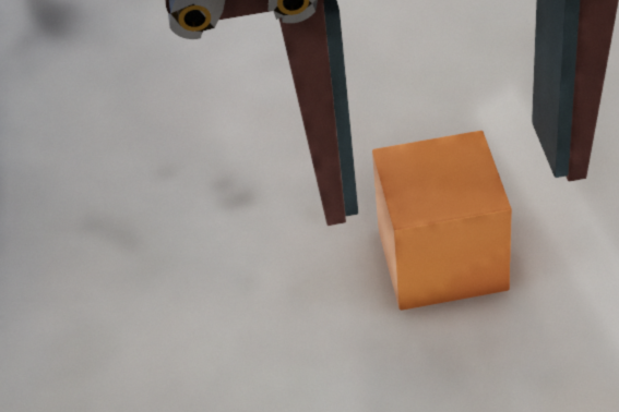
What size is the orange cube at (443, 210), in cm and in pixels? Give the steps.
Real size: about 3.9 cm
Endpoints: (430, 139), (459, 299)
Apparent size = sqrt((459 - 430)^2 + (299 - 139)^2) = 163 px
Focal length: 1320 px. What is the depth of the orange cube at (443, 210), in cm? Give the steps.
Distance = focal length * real size / apparent size = 1320 * 3.9 / 163 = 31.6 cm
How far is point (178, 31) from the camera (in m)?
0.244
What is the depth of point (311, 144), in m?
0.277
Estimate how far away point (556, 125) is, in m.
0.290
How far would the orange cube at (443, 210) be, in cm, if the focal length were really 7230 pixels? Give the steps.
Distance = focal length * real size / apparent size = 7230 * 3.9 / 163 = 173.0 cm
